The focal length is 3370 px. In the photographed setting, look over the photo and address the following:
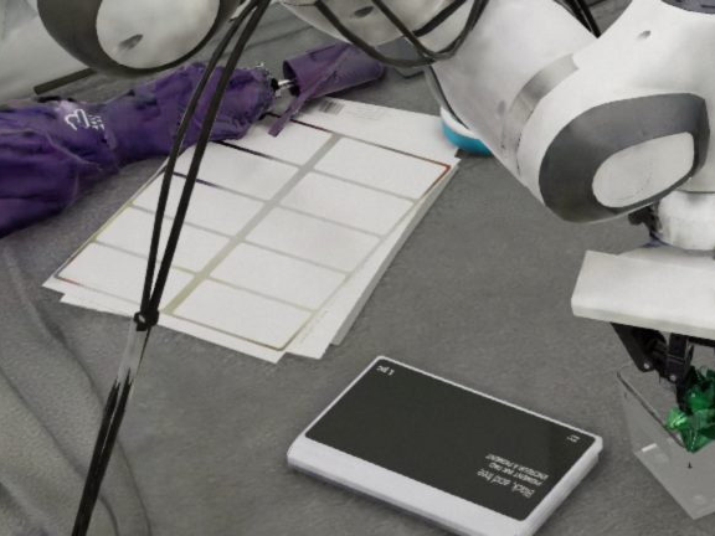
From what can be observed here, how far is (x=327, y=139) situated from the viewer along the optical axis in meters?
2.72

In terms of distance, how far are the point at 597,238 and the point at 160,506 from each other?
1.397ft

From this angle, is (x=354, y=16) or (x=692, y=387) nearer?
(x=354, y=16)

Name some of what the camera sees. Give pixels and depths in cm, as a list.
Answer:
- green bow (706, 391): 222.4 cm

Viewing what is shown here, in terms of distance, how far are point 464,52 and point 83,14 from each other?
41.4 centimetres

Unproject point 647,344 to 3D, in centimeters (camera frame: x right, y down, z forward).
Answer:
(19.3, 5.1, 223.7)

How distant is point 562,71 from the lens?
201.7 centimetres

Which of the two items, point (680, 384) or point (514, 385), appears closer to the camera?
point (680, 384)

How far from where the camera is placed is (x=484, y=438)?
239.3 centimetres

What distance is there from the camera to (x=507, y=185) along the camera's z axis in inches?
104.53

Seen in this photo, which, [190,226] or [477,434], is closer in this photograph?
[477,434]

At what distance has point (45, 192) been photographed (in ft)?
8.66

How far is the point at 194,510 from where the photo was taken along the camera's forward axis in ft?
7.87

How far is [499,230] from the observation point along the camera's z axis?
2611 millimetres

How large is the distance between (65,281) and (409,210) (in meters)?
0.27

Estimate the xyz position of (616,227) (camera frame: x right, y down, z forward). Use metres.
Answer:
(0.200, -0.031, 2.601)

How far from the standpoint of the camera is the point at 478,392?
7.984 feet

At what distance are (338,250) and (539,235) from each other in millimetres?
156
